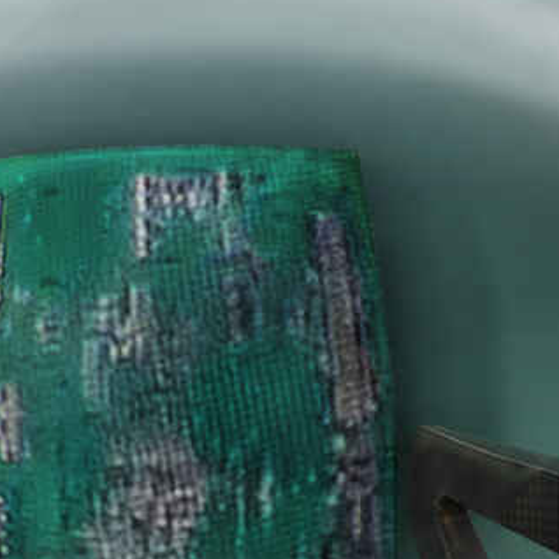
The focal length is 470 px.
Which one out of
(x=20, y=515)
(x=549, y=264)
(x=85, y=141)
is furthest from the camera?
(x=549, y=264)

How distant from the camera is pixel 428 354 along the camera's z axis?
112 millimetres

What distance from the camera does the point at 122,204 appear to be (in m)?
0.087

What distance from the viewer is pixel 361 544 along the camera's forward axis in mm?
78

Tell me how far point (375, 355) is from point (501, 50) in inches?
5.75

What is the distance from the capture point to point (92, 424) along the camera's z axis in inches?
2.91

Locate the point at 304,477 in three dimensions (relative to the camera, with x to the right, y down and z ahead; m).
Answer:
(0.005, 0.035, 0.079)

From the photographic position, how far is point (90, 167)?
0.088m

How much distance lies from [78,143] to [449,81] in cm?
11.8

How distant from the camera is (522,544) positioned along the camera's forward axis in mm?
104

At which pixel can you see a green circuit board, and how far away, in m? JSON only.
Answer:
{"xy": [134, 375], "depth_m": 0.078}

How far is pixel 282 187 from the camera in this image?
0.314 ft

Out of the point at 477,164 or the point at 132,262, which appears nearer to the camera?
the point at 132,262

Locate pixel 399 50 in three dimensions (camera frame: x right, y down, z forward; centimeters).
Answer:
(4.3, -7.7, 14.3)

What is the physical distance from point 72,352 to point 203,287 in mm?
27

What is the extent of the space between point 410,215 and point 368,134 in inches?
1.02

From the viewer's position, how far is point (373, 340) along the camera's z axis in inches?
3.55

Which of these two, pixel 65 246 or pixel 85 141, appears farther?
pixel 85 141
